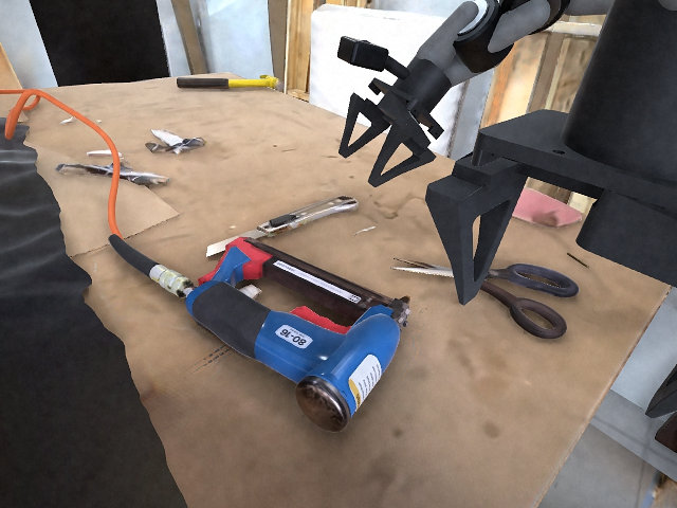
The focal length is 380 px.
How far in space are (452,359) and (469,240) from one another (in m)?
0.17

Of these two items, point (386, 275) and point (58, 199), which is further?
point (58, 199)

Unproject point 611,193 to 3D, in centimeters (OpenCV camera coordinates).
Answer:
(8.6, -1.9, 11.9)

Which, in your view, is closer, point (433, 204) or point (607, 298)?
point (433, 204)

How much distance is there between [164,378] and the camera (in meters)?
0.29

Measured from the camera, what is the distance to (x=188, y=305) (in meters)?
0.32

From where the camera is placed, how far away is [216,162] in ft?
2.01

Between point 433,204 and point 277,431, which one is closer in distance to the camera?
point 433,204

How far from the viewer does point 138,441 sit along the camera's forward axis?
9.78 inches

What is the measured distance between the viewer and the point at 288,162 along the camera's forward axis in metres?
0.63

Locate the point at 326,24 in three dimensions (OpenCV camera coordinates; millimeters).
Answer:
(-28, -526, 874)

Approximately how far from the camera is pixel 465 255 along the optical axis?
187 mm

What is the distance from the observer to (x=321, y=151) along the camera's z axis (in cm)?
68.0

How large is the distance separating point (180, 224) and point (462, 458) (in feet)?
1.25

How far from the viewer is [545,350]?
1.108 feet

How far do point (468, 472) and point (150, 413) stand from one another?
0.716 feet

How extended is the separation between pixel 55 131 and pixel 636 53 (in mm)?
821

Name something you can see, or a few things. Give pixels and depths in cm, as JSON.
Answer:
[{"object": "scissors", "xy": [570, 286], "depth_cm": 40.0}, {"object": "pink paper slip", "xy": [541, 209], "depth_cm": 54.5}, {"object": "crumpled grey scrap", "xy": [147, 180], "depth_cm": 52.6}, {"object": "silver utility knife", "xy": [294, 222], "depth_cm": 46.4}]
